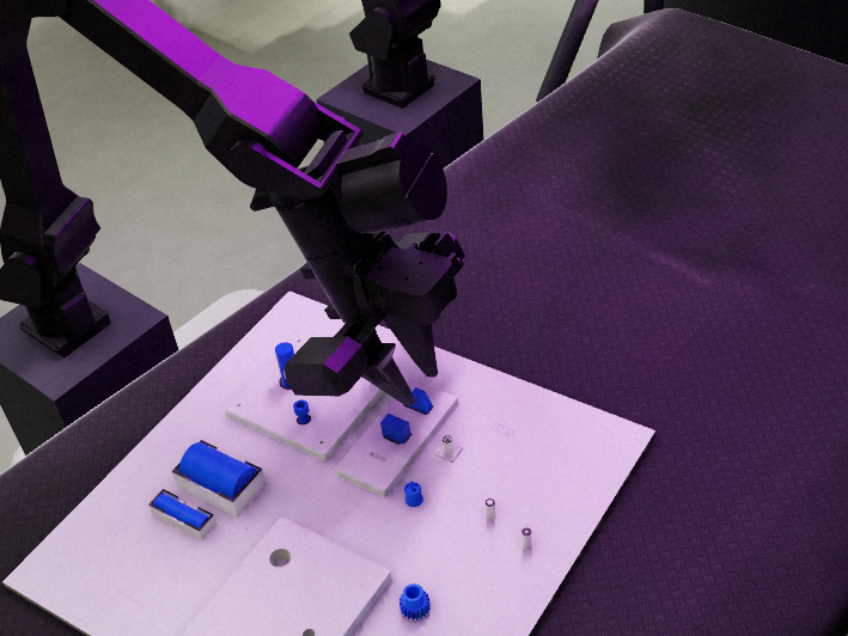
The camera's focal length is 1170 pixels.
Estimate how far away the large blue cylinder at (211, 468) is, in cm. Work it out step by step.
Actual size ≈ 5.9 cm
Opposite edges: (183, 455), (245, 484)
Apparent size = sqrt((245 - 183)^2 + (484 - 455)^2) = 68 px
Depth = focal length * actual size / apparent size = 1170 * 5.9 / 68 = 101.5 cm
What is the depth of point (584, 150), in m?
1.276
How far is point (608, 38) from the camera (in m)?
1.541
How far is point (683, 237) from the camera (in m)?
1.157
